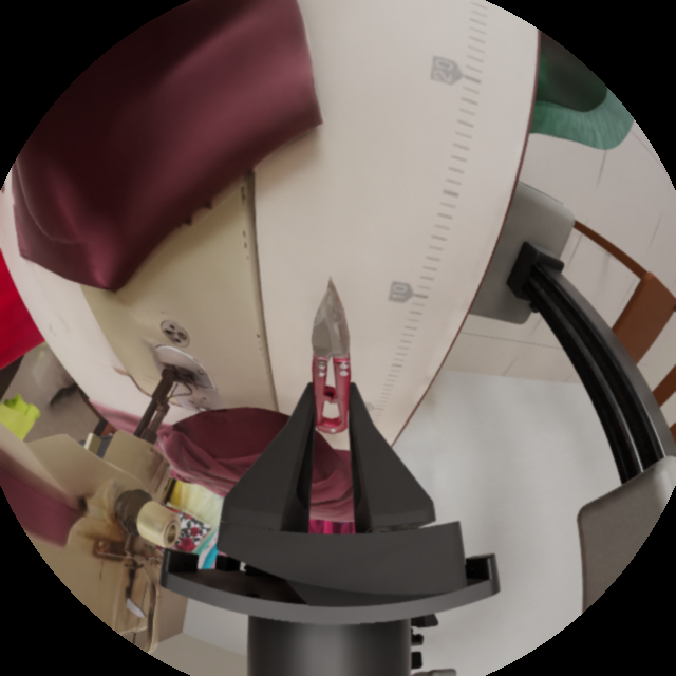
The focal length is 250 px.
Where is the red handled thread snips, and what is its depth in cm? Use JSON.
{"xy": [329, 313], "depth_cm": 9.0}
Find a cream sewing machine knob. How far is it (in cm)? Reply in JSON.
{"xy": [165, 532], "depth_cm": 7.2}
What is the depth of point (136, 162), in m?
0.07
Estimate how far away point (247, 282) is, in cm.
12.0
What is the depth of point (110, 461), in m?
0.11
